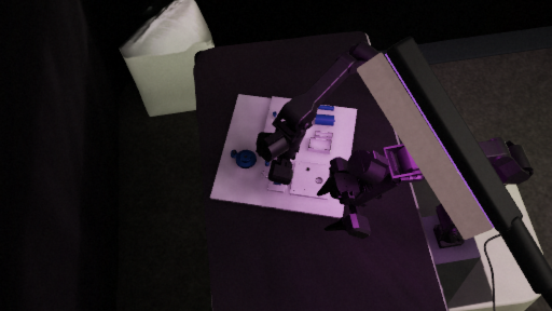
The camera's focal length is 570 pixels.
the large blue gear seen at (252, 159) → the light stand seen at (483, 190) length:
0.85 metres.
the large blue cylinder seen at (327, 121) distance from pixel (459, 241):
0.53 metres.
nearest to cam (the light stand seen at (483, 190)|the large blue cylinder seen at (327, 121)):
The light stand.
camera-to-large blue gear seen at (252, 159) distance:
1.70 metres.
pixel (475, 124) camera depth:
2.79 metres.
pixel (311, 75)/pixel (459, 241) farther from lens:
Pixel (311, 75).
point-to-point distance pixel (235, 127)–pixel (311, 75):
0.32 metres.
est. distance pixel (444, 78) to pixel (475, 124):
0.31 metres.
